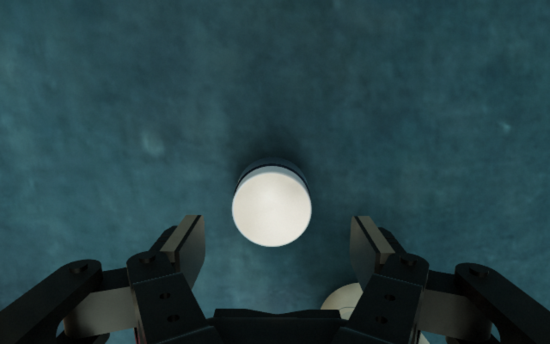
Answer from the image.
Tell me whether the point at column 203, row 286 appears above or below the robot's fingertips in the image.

Below

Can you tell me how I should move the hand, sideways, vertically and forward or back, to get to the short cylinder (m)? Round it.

left by 0.01, up by 0.02, forward by 0.04

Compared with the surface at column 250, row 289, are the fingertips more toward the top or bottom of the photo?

Top

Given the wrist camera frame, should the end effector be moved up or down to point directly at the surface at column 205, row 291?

down

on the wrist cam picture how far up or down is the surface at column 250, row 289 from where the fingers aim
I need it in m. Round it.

down by 0.06

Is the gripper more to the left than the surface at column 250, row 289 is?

No

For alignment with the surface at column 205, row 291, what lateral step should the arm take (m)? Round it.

left by 0.05

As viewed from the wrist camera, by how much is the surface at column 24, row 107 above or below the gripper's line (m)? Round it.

up by 0.05

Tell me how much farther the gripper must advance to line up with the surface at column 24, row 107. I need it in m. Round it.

0.05

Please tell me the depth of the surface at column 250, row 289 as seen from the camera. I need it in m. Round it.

0.22

